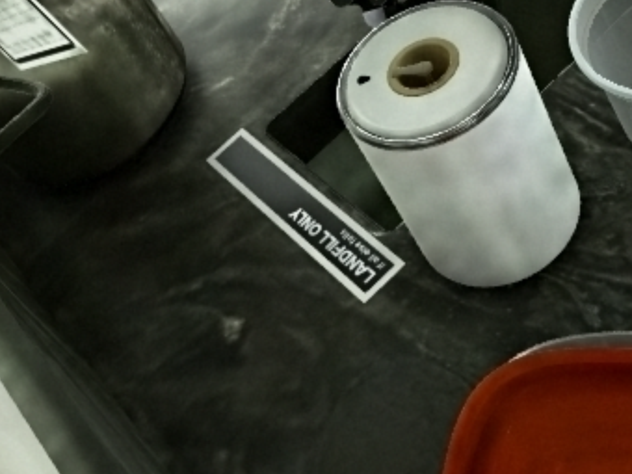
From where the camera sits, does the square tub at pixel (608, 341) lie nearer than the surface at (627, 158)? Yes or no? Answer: yes
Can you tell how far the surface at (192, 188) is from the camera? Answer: 29.1 inches
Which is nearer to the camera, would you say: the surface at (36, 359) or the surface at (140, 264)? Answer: the surface at (36, 359)
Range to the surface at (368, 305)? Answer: 24.6 inches
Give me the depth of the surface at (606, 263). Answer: 22.6 inches
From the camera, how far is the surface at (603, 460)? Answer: 18.2 inches
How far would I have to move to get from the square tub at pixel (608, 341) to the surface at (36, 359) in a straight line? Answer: 11.3 inches
